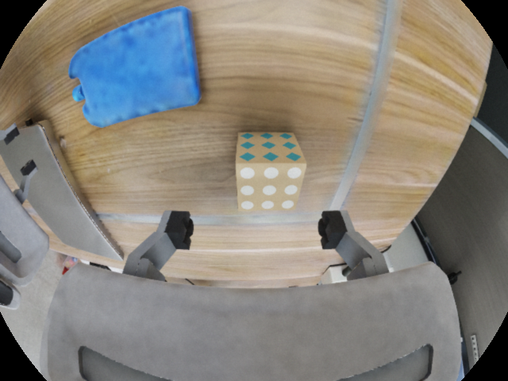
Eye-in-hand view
If we only count the gripper's forward direction, how far is the patterned cube from the fingertips? No need to be exact. The patterned cube: 5 cm.
is the patterned cube left of the jaws
True or false? false
Distance from the jaw tips to point column 332, row 150 along the approach axis? No need to be exact. Roughly 11 cm ahead of the tips.
State whether the flat blue container located at column 142, row 47 appears left or right of the gripper. The flat blue container located at column 142, row 47? left.
